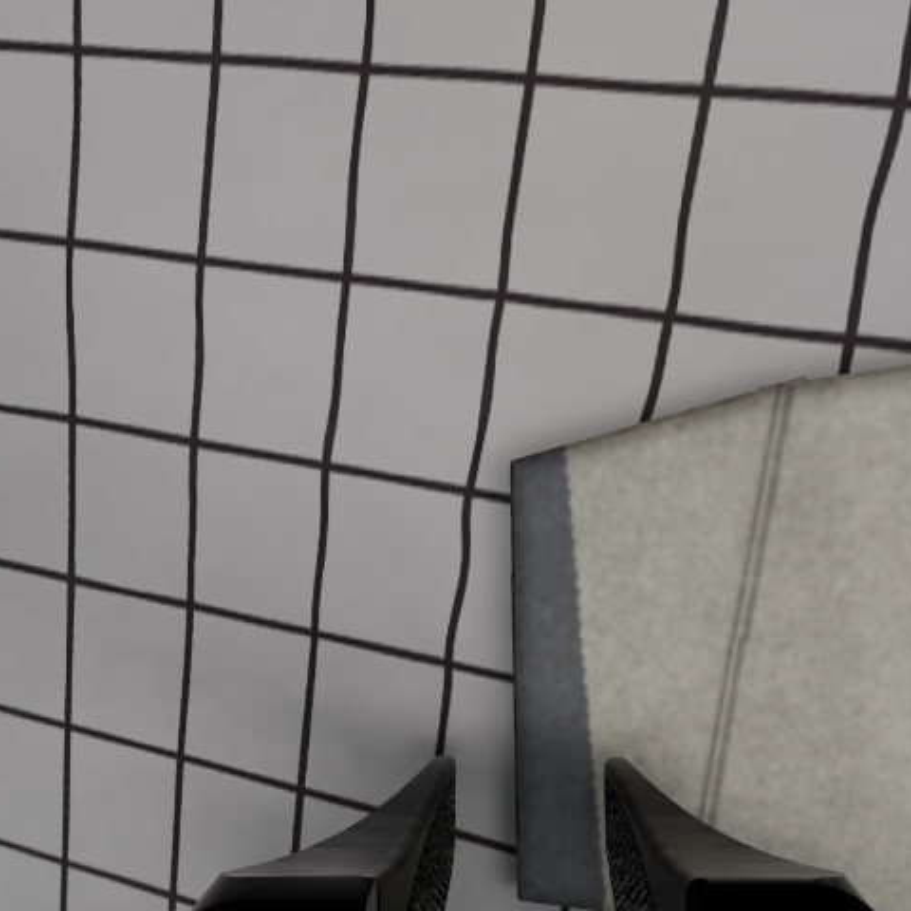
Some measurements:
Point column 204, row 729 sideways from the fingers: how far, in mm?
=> For point column 204, row 729: 96 millimetres to the left.
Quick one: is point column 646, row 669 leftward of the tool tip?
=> nope
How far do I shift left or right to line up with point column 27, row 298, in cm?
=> That's 14.1 centimetres to the left.
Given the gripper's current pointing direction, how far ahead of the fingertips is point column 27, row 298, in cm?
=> Roughly 2.6 centimetres.
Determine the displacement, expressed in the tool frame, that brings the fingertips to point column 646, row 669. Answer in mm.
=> Go 28 millimetres to the right, 29 millimetres up and 6 millimetres forward.
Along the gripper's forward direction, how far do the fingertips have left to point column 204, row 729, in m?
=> 0.039 metres ahead.
